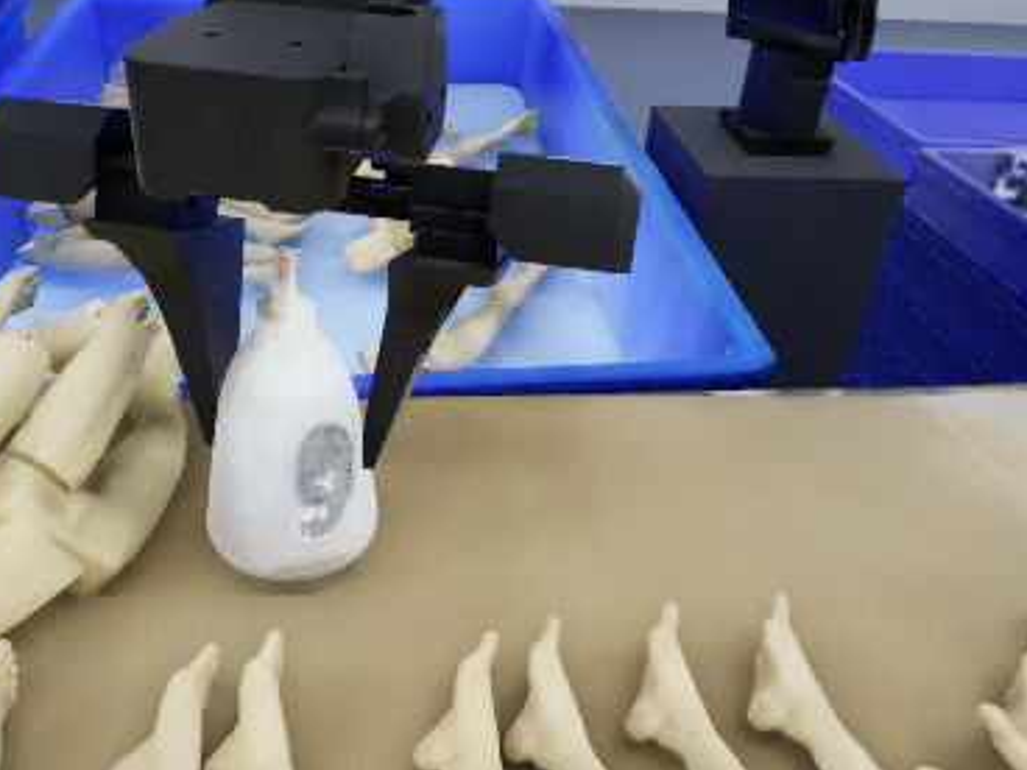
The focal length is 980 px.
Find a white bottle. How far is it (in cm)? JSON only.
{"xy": [280, 520], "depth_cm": 29.1}
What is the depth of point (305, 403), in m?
0.28
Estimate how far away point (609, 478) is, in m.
0.37
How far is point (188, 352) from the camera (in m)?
0.30
